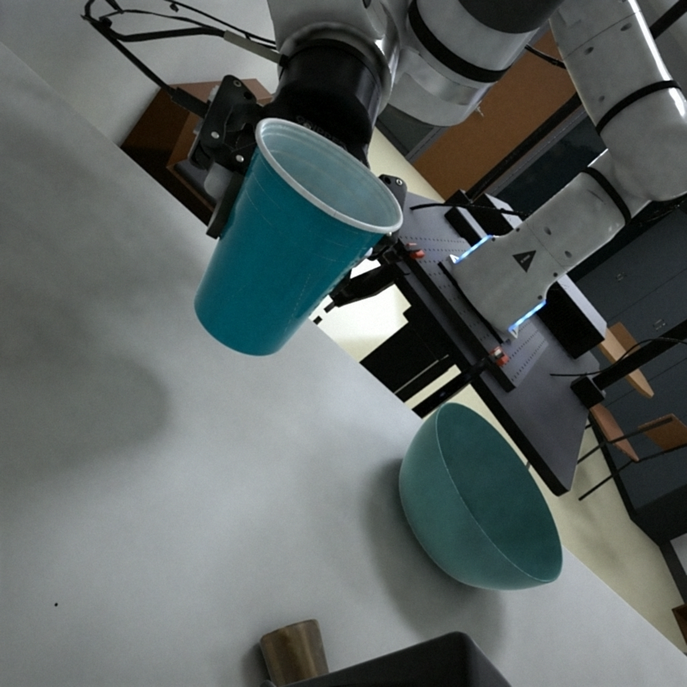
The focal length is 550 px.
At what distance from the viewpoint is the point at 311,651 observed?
28.5 cm

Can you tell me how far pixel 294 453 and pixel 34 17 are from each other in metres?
0.928

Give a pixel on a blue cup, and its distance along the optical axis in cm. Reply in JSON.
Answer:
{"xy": [284, 168], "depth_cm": 33.2}

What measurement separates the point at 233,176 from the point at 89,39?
1060 millimetres

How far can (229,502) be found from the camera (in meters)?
0.340

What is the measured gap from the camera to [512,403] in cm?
80.9

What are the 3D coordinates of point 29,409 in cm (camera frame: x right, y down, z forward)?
(-16.2, 3.4, 28.3)

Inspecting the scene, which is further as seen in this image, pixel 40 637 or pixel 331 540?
pixel 331 540

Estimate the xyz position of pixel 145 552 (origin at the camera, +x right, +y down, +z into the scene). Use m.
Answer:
(-0.101, 0.107, 0.281)

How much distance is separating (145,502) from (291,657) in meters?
0.111

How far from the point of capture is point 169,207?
501 mm

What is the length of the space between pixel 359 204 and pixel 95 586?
248 mm

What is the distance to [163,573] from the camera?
0.920ft

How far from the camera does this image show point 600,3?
737 millimetres

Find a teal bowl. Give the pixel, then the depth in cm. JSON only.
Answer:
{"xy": [516, 531], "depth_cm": 53.2}

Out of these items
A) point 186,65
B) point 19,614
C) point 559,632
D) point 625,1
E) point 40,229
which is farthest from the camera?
point 186,65

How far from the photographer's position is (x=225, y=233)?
1.001 ft

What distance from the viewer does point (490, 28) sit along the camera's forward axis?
40.9 centimetres

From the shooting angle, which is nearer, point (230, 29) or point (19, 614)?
point (19, 614)
